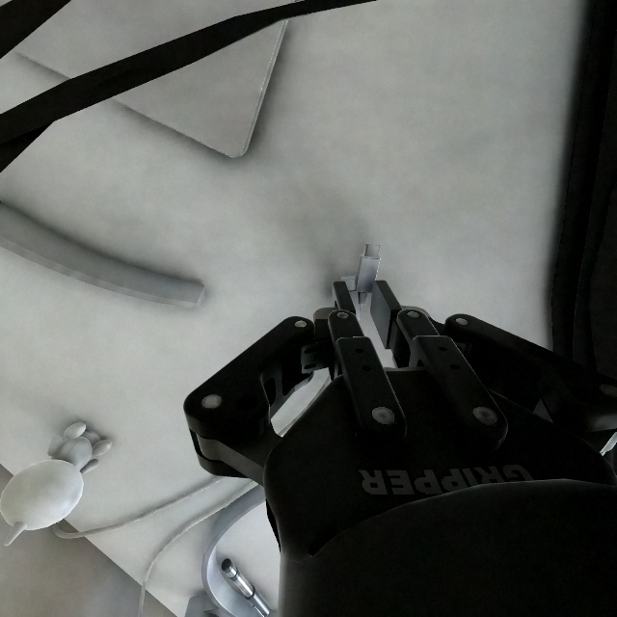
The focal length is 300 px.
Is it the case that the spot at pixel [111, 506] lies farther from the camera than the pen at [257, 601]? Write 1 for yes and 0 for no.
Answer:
0
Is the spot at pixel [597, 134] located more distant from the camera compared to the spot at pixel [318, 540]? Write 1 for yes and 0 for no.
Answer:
1
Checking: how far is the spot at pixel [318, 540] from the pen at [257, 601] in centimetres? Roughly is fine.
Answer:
46
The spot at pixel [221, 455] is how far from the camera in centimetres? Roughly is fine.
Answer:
8
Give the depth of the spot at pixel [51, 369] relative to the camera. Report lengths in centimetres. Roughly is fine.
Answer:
20
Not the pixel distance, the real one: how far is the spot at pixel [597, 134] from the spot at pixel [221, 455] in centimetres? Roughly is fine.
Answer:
20
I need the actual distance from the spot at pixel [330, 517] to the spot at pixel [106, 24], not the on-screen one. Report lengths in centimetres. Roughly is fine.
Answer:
18
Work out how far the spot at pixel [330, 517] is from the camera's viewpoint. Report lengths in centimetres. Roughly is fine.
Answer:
6
